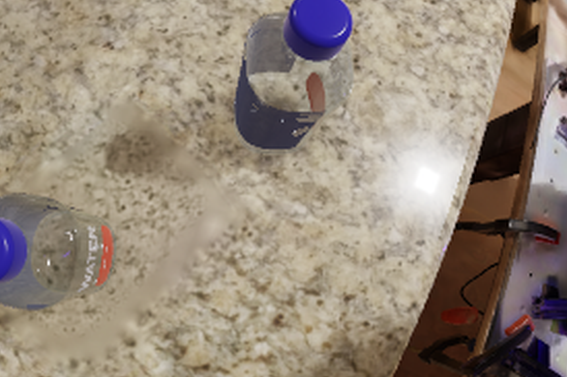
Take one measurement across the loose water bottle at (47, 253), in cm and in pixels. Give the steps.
True size ≈ 5.7 cm
Edges: (44, 308), (50, 199)
Size in pixels = √((50 − 44)² + (308 − 199)²) = 109 px
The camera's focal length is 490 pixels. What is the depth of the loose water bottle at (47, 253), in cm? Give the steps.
Distance = focal length × true size / size in pixels = 490 × 5.7 / 109 = 25.6 cm
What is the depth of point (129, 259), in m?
0.375
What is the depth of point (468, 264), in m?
1.245
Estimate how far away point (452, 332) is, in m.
1.241
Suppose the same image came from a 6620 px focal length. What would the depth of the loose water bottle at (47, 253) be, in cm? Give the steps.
Distance = focal length × true size / size in pixels = 6620 × 5.7 / 109 = 346.2 cm
